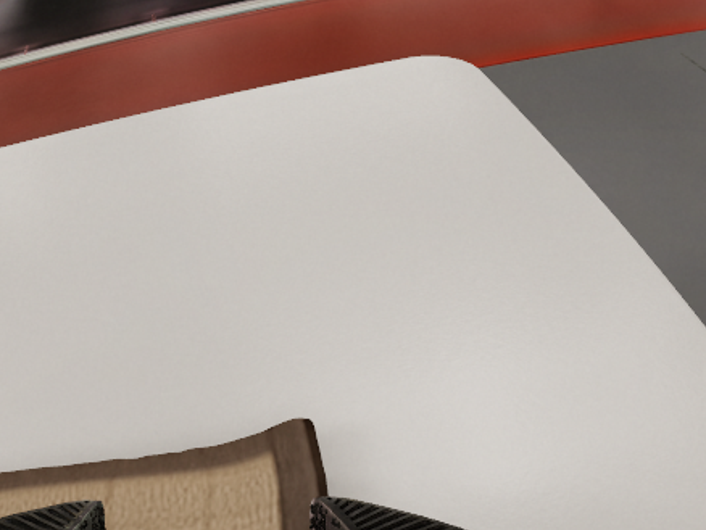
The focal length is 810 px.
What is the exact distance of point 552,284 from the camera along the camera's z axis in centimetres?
35.0

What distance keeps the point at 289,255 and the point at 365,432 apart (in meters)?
0.113

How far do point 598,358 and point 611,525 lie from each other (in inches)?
3.06

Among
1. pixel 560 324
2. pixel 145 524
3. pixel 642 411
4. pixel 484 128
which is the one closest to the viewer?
pixel 145 524

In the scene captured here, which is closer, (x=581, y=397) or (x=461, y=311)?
(x=581, y=397)

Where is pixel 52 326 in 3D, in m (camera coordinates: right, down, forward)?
(-0.137, 0.029, 0.352)

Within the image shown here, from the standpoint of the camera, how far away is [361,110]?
0.484 m

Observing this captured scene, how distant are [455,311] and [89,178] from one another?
0.774ft

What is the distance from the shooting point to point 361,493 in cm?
27.3

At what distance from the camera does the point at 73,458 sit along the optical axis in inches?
11.45

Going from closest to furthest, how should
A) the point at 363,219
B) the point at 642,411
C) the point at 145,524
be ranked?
the point at 145,524
the point at 642,411
the point at 363,219

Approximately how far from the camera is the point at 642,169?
70.96 inches

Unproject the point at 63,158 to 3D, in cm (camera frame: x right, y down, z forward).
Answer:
(-17.7, -6.6, 47.3)

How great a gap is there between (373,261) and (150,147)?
0.179 metres

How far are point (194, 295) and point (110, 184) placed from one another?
0.121 m

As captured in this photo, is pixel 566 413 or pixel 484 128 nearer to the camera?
pixel 566 413

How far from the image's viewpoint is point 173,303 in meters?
0.359

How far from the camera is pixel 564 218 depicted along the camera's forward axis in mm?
386

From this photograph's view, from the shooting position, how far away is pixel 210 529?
25.1cm

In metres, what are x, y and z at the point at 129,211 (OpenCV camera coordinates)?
(-0.119, -0.029, 0.420)

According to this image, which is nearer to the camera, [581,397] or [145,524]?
[145,524]

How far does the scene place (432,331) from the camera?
334 mm

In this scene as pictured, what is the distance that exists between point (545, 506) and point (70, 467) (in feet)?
0.552
